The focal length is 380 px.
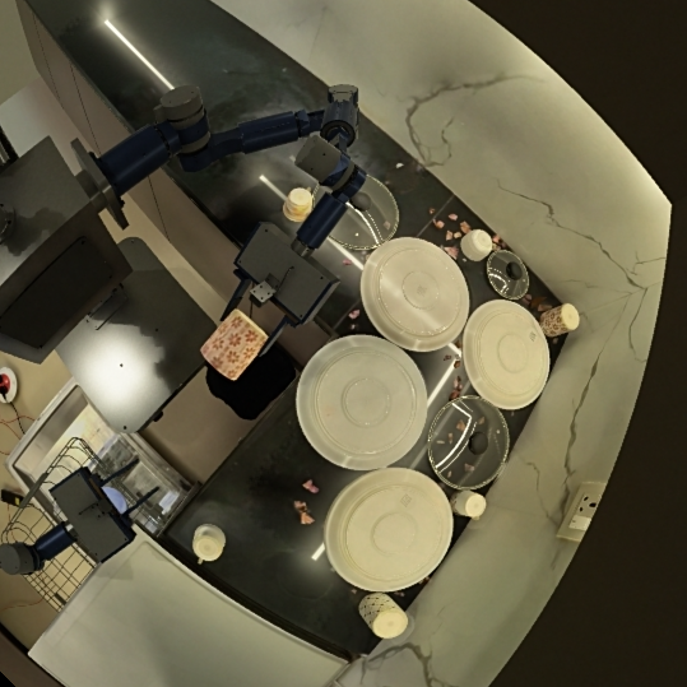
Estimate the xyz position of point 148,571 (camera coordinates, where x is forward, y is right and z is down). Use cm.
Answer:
(65.4, -43.4, 50.5)

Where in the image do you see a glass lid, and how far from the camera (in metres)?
(483, 430), 0.868 metres

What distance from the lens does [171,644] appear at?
62.2 centimetres

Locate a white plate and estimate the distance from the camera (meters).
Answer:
(367, 393), 0.829 meters

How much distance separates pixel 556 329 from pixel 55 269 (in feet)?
3.82

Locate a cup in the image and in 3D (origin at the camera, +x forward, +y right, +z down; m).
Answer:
[224, 348], at (0.596, -0.192, 0.012)

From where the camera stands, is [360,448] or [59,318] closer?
[59,318]

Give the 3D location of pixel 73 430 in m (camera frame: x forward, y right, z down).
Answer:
(1.218, -1.069, 0.376)

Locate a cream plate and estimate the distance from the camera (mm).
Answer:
(397, 529), 779 mm

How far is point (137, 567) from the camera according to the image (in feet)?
2.13

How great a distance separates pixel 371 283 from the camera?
0.89 metres

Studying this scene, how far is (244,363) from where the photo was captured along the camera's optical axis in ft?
2.03

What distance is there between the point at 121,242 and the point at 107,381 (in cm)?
50.0

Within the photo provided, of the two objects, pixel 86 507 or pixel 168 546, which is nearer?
pixel 86 507

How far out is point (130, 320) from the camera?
3.865ft

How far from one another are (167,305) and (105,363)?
0.31m

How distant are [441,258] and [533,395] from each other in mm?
462

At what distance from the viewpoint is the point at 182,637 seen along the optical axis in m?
0.63

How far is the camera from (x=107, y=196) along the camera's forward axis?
0.47 m

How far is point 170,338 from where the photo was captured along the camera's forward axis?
47.49 inches

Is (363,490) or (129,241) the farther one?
(129,241)
